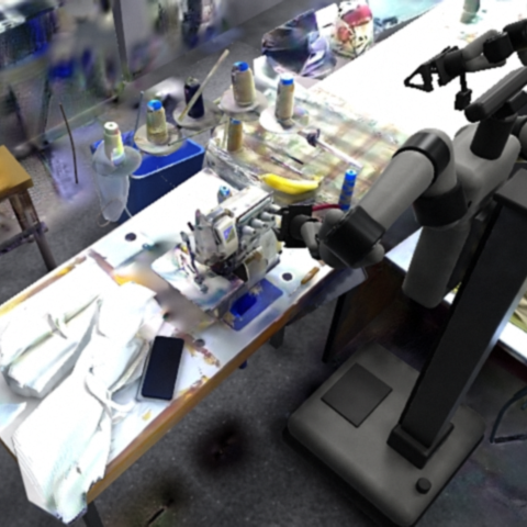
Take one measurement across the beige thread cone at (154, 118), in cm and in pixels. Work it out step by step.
Actual span: about 11.6 cm
Edges: (152, 99), (158, 142)
Apparent span = sqrt((158 - 152)^2 + (142 - 99)^2) = 43 px
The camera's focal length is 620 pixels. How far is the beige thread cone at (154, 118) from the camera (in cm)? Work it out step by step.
Distance = focal length * actual span / apparent span = 620 * 11.6 / 43 = 167.3 cm
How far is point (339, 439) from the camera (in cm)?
197.1
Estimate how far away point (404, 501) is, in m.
1.84
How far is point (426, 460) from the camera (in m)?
1.84
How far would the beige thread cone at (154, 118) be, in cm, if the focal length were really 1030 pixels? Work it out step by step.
Distance = focal length * actual span / apparent span = 1030 * 11.6 / 43 = 277.9 cm
